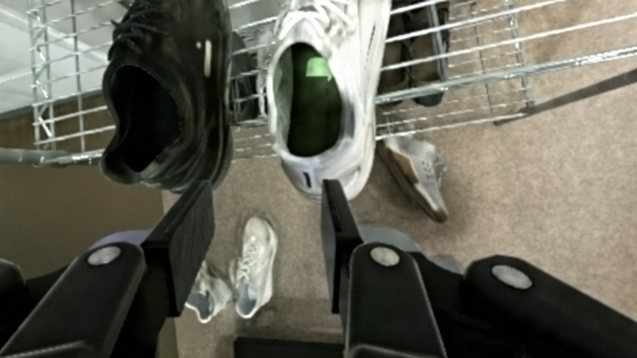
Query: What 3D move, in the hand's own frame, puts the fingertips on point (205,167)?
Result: Left by 8.2 cm / down by 5.0 cm / forward by 18.1 cm
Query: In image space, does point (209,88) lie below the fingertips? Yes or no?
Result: No
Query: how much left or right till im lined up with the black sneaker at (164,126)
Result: Left by 13.9 cm
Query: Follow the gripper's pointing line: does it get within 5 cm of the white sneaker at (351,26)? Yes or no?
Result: No
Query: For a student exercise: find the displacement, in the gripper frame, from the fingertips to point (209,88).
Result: Left by 8.0 cm / up by 3.0 cm / forward by 21.4 cm
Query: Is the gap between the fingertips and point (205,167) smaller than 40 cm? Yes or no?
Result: Yes
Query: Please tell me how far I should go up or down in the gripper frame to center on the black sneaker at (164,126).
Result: Down by 1.3 cm
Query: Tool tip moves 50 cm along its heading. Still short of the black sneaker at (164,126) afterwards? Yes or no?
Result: No
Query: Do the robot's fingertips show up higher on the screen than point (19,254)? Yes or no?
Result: Yes
